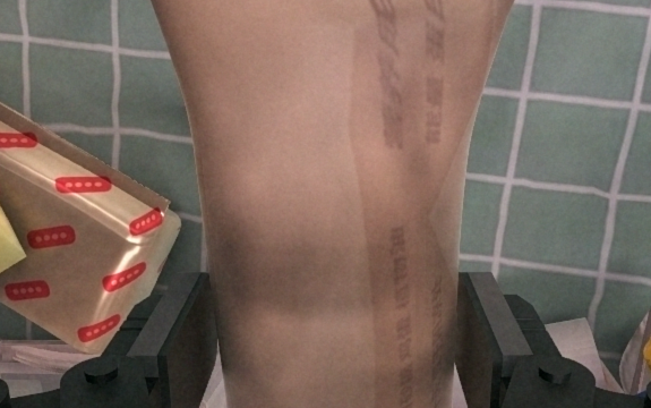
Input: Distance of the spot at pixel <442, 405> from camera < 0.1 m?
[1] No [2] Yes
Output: [1] No
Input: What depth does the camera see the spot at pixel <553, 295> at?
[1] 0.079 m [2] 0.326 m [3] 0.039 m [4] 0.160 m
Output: [2] 0.326 m
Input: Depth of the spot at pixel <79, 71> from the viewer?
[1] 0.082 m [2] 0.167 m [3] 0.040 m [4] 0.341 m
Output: [4] 0.341 m
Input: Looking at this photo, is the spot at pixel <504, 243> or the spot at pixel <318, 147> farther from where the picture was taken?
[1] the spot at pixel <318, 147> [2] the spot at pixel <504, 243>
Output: [2] the spot at pixel <504, 243>
